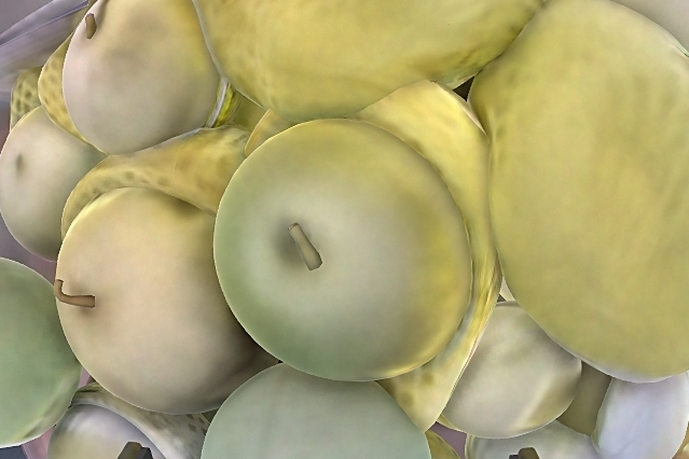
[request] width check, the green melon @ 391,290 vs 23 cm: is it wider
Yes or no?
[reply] no
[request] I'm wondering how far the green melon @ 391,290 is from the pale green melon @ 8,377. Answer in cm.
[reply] approx. 17.3 cm
